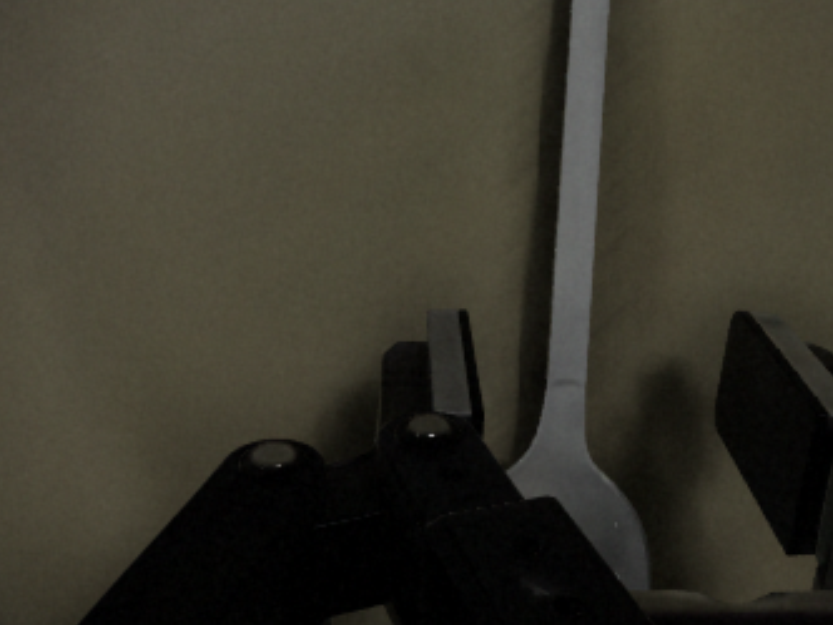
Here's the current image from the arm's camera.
The gap between the jaw tips and the surface at (427, 18) is about 62 millimeters.
